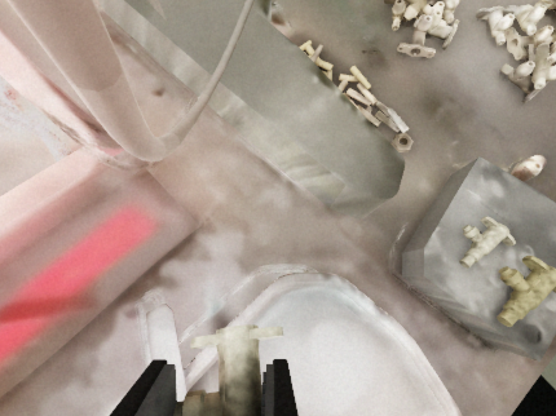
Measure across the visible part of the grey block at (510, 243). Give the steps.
Real size: about 14.4 cm
Edges: (461, 322), (541, 194)
Size in the image = sqrt((541 - 461)^2 + (322 - 194)^2) = 151 px
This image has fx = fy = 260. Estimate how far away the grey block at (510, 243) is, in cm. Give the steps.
Depth = focal length * real size / size in the image = 260 * 14.4 / 151 = 24.8 cm
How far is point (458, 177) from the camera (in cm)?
27.2
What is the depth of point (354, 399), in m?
0.20
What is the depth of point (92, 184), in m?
0.14
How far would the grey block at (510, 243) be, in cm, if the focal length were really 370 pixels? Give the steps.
Depth = focal length * real size / size in the image = 370 * 14.4 / 151 = 35.3 cm
